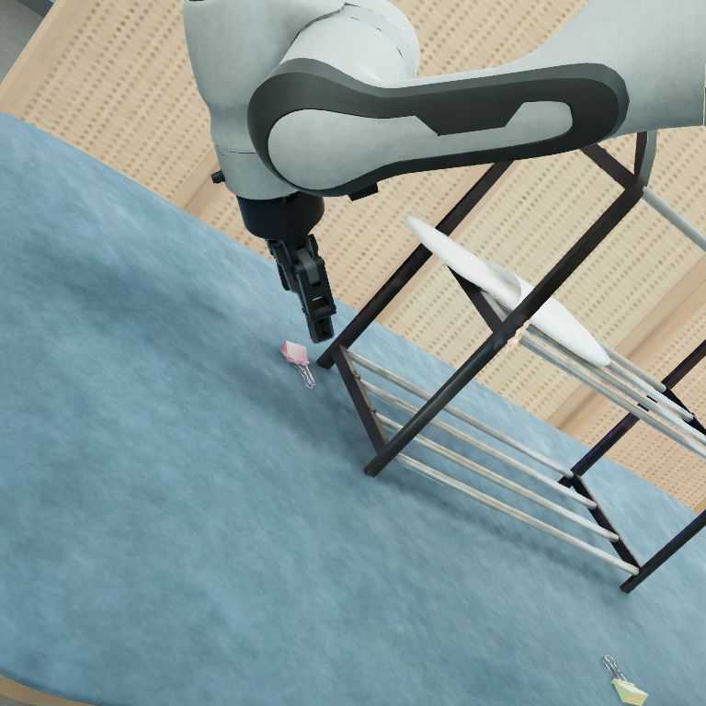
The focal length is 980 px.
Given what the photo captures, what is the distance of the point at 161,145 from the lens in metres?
1.342

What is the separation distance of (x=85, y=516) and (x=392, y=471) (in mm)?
424

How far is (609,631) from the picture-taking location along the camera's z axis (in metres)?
1.021

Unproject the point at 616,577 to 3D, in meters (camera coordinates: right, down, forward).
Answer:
(0.315, 0.269, 1.169)

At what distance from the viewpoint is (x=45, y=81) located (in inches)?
46.23

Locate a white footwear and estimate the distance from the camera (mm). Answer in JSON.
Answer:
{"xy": [472, 270], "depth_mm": 911}

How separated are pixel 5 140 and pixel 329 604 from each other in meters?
0.572

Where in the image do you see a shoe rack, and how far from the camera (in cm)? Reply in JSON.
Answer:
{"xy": [504, 323], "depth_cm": 85.6}

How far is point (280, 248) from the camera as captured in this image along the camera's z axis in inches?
34.84

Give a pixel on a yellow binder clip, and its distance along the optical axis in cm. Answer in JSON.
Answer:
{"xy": [639, 699], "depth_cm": 91.9}

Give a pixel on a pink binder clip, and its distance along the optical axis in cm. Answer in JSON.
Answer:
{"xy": [300, 353], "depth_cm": 102.4}

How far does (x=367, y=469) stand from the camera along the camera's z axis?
3.009 ft

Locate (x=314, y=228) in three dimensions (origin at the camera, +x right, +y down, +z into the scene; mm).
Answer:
(-61, -199, 1563)

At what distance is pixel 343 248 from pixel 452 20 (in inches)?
15.61

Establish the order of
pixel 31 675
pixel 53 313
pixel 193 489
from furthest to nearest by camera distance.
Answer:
pixel 53 313 → pixel 193 489 → pixel 31 675

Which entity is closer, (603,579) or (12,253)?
(12,253)

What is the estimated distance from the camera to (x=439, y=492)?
1.007 meters

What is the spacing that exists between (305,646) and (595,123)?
1.291 feet

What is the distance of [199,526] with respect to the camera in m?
0.670

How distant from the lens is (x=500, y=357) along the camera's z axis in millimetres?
1777

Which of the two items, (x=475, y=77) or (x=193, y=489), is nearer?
(x=475, y=77)
